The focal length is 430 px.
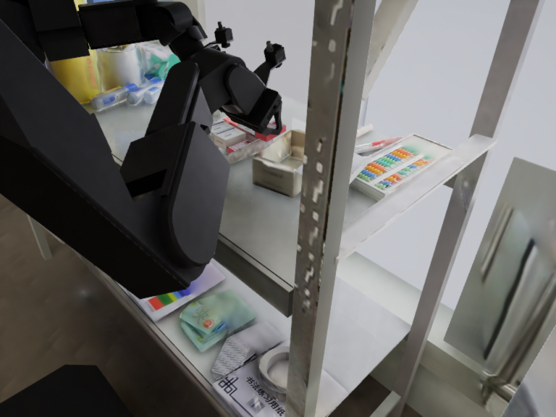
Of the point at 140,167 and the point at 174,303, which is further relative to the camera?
the point at 174,303

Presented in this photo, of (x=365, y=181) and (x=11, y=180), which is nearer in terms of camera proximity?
(x=11, y=180)

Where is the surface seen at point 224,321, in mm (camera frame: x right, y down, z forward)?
(-136, 288, 1109)

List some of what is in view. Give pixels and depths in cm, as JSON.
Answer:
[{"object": "grey packet", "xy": [262, 337], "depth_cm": 107.8}, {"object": "green packet", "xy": [201, 321], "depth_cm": 110.8}]

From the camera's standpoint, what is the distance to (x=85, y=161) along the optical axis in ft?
1.155

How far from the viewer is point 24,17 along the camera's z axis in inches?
31.00

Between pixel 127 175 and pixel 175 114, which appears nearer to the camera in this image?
pixel 127 175

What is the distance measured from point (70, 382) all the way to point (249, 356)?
1.724 ft

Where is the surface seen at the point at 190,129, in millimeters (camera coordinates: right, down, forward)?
(-96, -87, 478)

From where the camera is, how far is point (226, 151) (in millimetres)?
880

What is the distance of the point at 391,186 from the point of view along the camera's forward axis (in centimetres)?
75.8

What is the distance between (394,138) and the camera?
921 millimetres

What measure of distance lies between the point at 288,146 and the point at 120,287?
68.6 centimetres

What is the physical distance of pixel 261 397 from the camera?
94.9 cm

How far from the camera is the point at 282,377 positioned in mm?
993

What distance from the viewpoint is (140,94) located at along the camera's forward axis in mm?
1065

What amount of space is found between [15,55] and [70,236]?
15.2 cm

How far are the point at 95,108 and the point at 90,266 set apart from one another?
54.2 cm
